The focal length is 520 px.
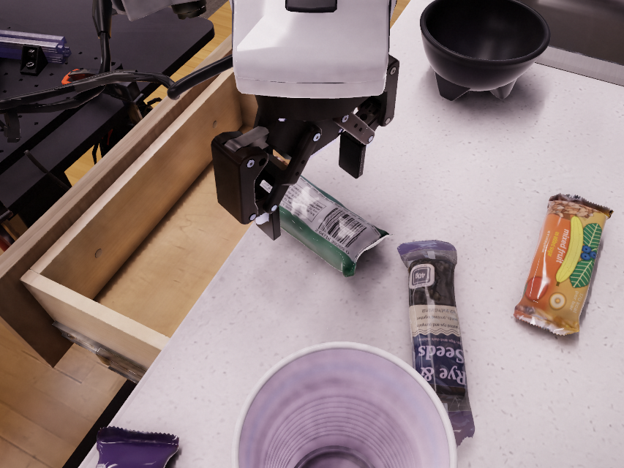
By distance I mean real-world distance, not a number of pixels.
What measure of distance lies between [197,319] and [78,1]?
62.9 centimetres

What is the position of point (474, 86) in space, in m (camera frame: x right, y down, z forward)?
(0.156, -0.141, 0.500)

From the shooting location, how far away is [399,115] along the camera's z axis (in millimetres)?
515

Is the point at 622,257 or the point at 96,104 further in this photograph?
the point at 96,104

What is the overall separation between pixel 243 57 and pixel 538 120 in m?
0.39

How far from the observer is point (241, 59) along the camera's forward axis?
20.9cm

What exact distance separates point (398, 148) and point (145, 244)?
315 millimetres

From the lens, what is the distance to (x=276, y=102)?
294 millimetres

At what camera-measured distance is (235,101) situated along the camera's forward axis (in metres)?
0.69

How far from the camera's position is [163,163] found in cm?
59.6

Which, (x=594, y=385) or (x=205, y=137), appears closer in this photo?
(x=594, y=385)

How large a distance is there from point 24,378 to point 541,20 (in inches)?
50.71

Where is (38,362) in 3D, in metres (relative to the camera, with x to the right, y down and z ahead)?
(-0.658, 0.309, 1.269)

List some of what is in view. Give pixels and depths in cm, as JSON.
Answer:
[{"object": "green snack bar", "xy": [333, 232], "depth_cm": 39.7}, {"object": "black bowl", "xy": [496, 47], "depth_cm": 54.7}, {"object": "orange snack bar", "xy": [547, 283], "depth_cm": 37.0}]

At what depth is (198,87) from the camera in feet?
2.06

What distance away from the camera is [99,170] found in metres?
0.54

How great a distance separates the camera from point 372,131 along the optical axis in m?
0.39

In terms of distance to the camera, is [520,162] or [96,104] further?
[96,104]
